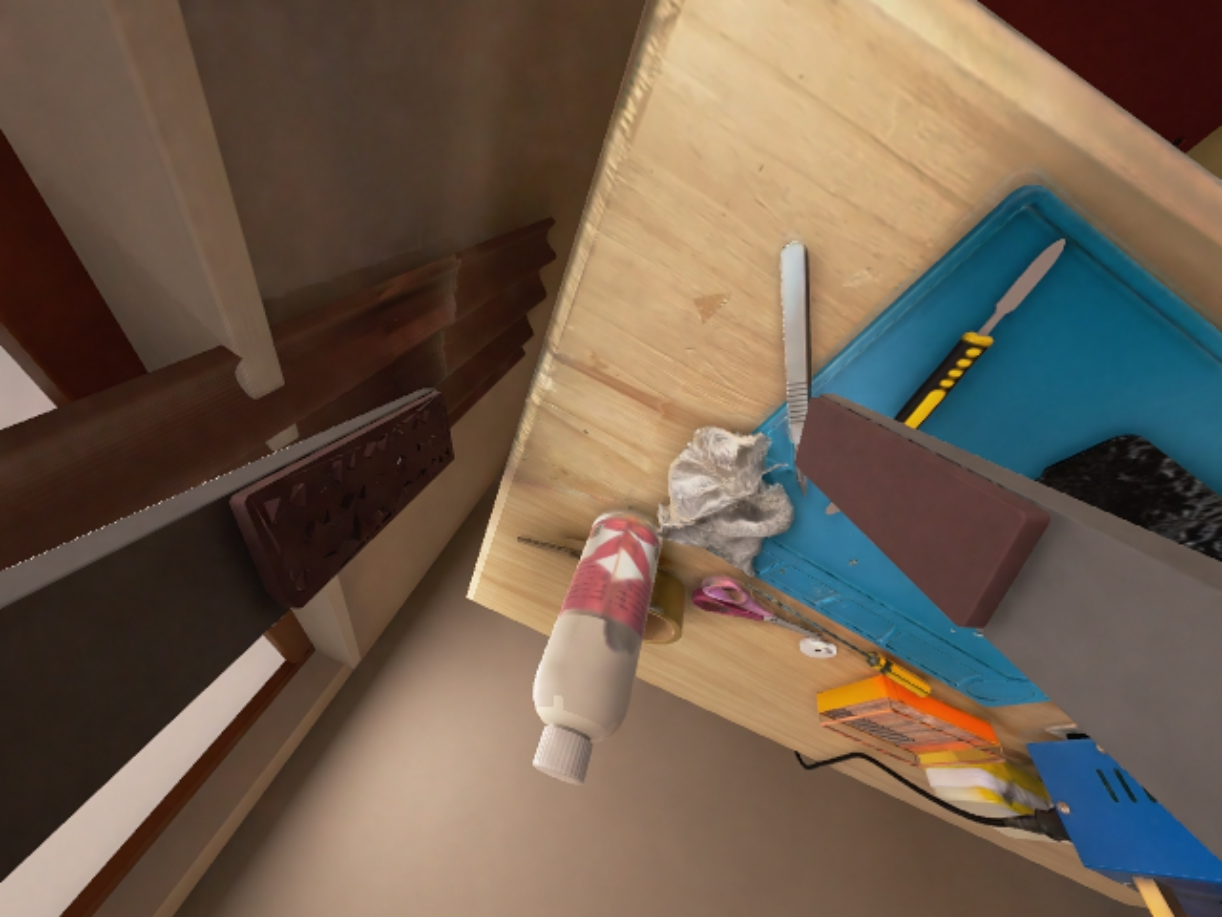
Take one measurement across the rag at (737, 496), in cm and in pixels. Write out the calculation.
True span ≈ 8.4 cm
Edge pixels: (670, 467), (792, 520)
Span in pixels = √((792 - 670)² + (520 - 467)²) = 133 px
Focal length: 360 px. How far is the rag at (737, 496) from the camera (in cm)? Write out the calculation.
Distance from the camera = focal length · true span / span in pixels = 360 · 8.4 / 133 = 22.7 cm
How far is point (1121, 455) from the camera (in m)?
0.162
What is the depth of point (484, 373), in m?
0.545
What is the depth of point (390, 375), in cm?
34.8
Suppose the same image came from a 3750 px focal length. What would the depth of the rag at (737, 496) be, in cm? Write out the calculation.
Distance from the camera = focal length · true span / span in pixels = 3750 · 8.4 / 133 = 236.8 cm
